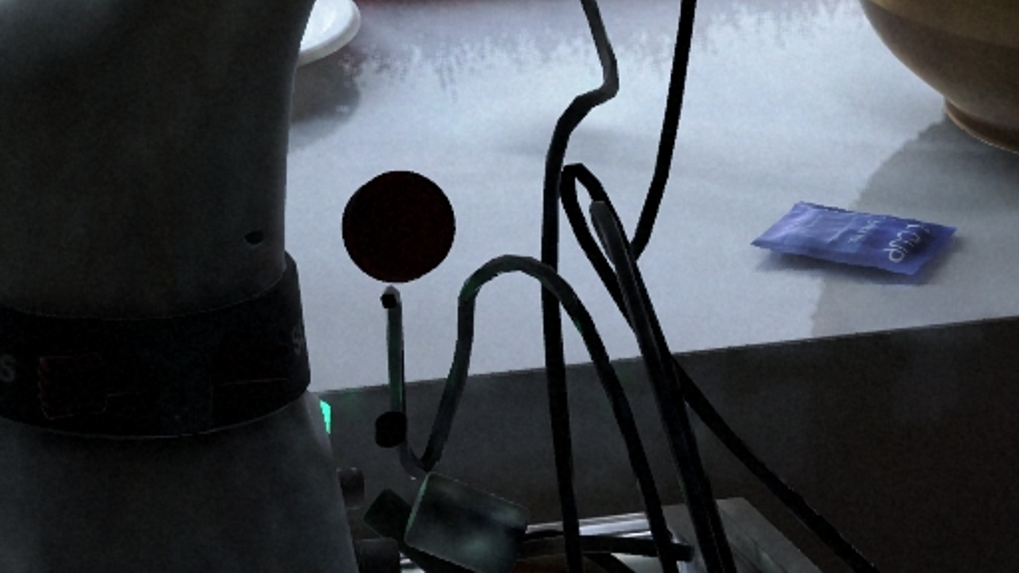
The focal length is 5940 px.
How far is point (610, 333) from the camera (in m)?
2.451
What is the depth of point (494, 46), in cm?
283.2
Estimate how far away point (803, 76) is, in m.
2.798
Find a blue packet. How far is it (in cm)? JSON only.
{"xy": [791, 233], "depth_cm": 255.1}
